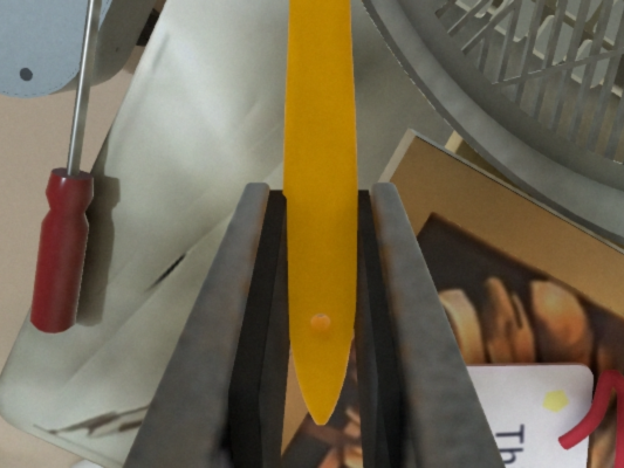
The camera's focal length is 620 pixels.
camera to the surface at (98, 176) distance pls
(Unit: cm) Reply in plain English. The range from the camera to the surface at (98, 176) is 30.1 centimetres.
Answer this for the image: the surface at (54, 149) closer to the camera than the red screwdriver seen at (60, 263)? No
Which is closest to the camera between the surface at (509, 312) and the surface at (616, 90)? Reply in plain English. Depth-wise, of the surface at (509, 312) and the surface at (616, 90), the nearer is the surface at (509, 312).
